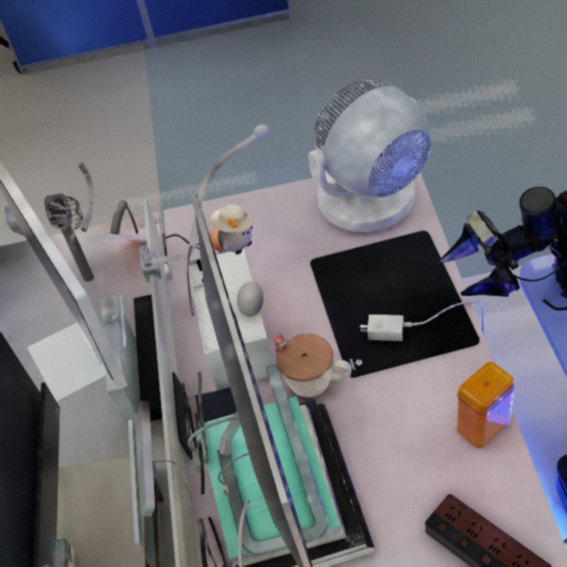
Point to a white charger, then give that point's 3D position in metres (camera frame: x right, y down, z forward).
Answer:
[393,330], at (0.208, 0.088, 1.625)

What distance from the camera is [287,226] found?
1.886 metres

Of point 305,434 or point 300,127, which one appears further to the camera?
point 300,127

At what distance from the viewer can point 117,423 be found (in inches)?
63.53

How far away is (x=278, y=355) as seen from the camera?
1.567 metres

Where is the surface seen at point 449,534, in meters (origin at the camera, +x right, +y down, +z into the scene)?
(0.261, 0.395, 1.358)

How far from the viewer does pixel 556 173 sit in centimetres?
293.1

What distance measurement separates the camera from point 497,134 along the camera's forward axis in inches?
121.85

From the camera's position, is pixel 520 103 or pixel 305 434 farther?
pixel 520 103

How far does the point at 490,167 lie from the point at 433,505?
1.803 metres

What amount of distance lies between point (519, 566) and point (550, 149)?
2.005 m

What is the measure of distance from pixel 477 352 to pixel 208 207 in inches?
27.61

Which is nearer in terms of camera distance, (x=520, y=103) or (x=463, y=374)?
(x=463, y=374)

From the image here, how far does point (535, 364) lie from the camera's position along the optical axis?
245.4cm

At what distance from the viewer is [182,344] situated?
1714 millimetres

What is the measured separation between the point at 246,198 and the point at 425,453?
29.65 inches

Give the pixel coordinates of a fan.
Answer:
[375, 176]

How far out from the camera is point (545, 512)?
4.574ft

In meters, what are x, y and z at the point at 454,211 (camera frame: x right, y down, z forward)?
(0.569, -0.241, 2.879)
